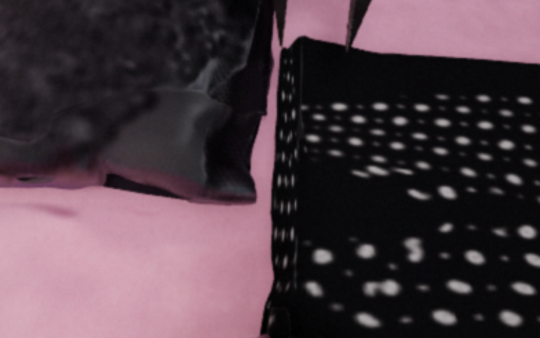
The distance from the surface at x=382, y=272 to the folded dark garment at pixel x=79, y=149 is 16 centimeters.
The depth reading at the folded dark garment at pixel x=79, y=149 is 23 centimeters.
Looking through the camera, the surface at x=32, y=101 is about 23 centimeters away.
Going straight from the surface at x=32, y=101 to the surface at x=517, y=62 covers 29 centimeters.
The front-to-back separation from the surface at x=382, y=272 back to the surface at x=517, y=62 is 7 centimeters.
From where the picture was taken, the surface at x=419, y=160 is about 27 centimeters away.
